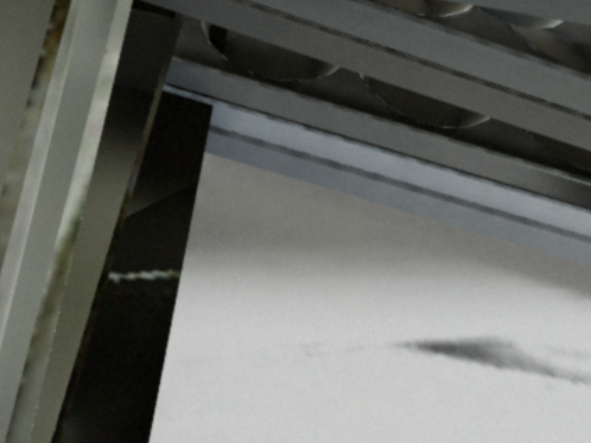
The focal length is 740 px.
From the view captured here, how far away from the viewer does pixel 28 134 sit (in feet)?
0.317

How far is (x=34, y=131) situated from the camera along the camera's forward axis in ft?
0.319

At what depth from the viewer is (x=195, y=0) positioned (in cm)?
30.3

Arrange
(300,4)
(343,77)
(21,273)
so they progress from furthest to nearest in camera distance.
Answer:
(343,77) → (300,4) → (21,273)

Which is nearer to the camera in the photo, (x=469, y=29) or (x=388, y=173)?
(x=469, y=29)

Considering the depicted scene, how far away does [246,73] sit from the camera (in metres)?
0.343

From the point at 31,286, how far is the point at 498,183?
23.8cm

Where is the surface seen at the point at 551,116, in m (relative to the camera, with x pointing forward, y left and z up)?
(0.316, -0.107, 0.045)

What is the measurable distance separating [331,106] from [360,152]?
3.1 centimetres

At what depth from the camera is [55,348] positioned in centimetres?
21.6

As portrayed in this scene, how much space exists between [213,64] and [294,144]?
0.053m

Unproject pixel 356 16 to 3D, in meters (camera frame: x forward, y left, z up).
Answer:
(0.294, -0.024, 0.082)

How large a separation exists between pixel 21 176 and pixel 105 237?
0.502ft

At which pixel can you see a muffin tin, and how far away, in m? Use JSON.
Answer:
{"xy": [548, 244], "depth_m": 0.373}

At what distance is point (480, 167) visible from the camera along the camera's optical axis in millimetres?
343

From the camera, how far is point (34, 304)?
0.553 feet

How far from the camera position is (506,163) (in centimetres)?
33.8
